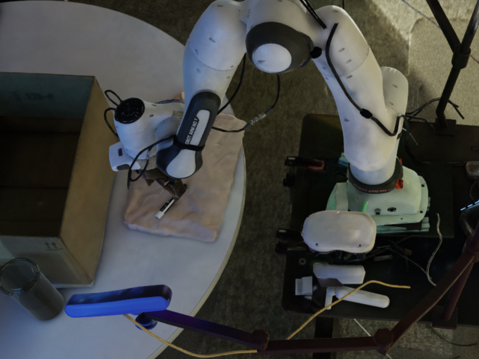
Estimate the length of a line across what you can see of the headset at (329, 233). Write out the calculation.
Real size ≈ 15.5 cm
Endpoints: (309, 248), (362, 212)
Size in the image = sqrt((362 - 309)^2 + (248 - 212)^2) = 64 px
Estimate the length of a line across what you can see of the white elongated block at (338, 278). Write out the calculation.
Real size ≈ 11.5 cm
Endpoints: (320, 285), (364, 270)
Size in the image = sqrt((364 - 320)^2 + (285 - 270)^2) = 46 px
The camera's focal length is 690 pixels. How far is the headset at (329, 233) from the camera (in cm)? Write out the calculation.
Depth = focal length * real size / size in the image = 690 * 15.5 / 64 = 167.1 cm
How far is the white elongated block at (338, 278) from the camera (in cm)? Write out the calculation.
Depth = focal length * real size / size in the image = 690 * 11.5 / 46 = 172.5 cm
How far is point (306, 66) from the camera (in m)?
3.023
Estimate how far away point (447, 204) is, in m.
1.847
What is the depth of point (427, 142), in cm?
195.5
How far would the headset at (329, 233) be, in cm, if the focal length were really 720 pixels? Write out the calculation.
Depth = focal length * real size / size in the image = 720 * 15.5 / 64 = 174.4 cm
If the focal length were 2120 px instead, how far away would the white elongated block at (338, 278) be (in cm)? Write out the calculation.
Depth = focal length * real size / size in the image = 2120 * 11.5 / 46 = 530.0 cm
